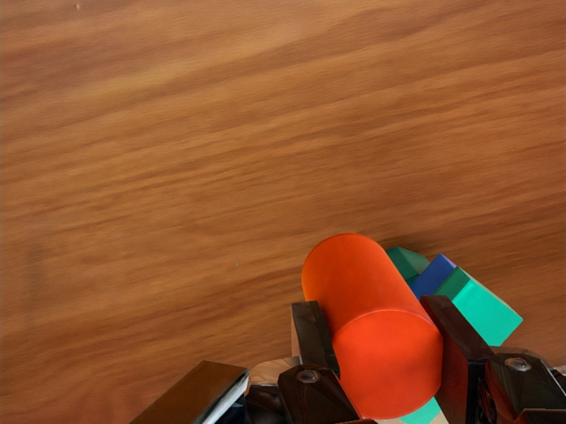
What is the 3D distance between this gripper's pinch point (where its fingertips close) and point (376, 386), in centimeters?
2.2

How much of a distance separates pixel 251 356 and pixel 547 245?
0.164 metres

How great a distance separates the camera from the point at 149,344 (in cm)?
32.1

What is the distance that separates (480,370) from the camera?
0.430ft

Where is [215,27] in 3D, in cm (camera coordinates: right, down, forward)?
(-3.0, -8.3, 28.3)

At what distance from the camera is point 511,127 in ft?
1.007

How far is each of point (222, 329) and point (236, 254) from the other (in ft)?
0.136

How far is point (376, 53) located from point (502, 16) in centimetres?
6.1

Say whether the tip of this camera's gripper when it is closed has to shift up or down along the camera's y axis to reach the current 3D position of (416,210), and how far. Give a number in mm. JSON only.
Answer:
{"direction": "up", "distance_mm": 33}

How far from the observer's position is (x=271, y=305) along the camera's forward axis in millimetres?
321

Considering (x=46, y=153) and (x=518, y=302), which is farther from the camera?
(x=518, y=302)

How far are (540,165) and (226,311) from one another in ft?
0.569

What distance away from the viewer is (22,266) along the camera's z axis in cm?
30.5

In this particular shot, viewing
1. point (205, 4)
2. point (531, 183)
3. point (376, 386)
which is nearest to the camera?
point (376, 386)

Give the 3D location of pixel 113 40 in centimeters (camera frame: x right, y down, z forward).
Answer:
(-7.5, -7.7, 28.0)

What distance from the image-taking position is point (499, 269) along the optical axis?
0.327 m

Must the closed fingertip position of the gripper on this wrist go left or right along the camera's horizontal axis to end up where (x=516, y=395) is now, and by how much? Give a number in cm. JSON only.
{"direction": "right", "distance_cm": 1.9}

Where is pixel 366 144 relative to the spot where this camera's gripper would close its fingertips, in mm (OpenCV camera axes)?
(18, -65, 134)

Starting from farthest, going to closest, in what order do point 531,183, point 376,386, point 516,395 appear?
point 531,183, point 376,386, point 516,395

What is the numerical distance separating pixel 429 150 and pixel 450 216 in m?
0.036

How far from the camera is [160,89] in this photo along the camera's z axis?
0.944 feet

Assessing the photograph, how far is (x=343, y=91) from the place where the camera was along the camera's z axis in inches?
11.62

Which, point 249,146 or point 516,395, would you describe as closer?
point 516,395

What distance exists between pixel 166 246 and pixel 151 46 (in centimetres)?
9.5

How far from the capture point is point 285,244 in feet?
1.027

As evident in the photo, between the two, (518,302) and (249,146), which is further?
(518,302)

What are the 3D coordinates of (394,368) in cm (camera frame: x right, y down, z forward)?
(2.6, 3.7, 14.8)
